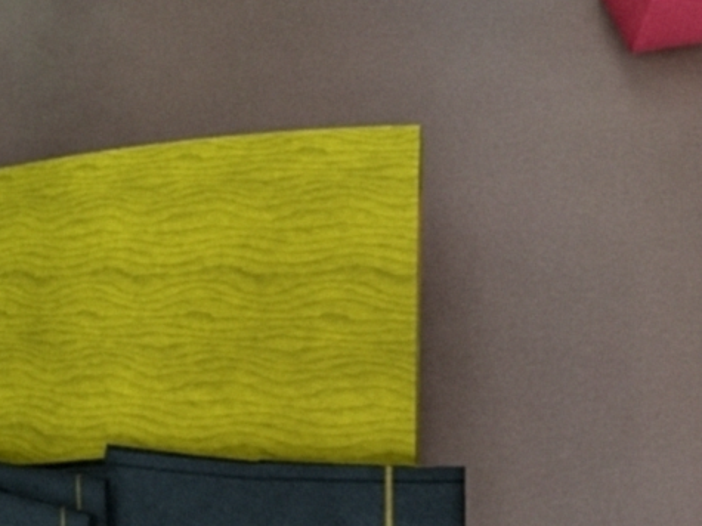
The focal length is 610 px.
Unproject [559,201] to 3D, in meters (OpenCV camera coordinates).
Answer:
(0.123, -0.038, 0.346)

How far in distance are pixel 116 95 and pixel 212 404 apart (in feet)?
0.929

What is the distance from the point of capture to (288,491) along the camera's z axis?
0.771 ft

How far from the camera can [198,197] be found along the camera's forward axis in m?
0.291

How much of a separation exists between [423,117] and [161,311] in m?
0.202

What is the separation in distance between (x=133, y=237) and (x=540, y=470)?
9.71 inches

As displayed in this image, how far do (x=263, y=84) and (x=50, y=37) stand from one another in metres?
0.230

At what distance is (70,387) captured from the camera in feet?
0.909

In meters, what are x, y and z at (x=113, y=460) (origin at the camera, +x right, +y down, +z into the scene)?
(-0.112, 0.086, 0.254)

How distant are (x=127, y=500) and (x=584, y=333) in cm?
25.4

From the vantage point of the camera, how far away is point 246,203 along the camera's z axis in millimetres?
285

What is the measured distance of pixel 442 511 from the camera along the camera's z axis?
0.222 metres

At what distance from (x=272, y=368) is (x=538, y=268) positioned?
6.59 inches

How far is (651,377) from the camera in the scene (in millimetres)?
307

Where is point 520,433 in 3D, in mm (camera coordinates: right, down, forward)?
(92, 93, 313)

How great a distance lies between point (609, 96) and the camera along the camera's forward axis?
36.1 cm

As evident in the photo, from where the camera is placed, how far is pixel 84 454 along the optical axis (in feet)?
0.873

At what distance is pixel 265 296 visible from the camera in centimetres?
27.0
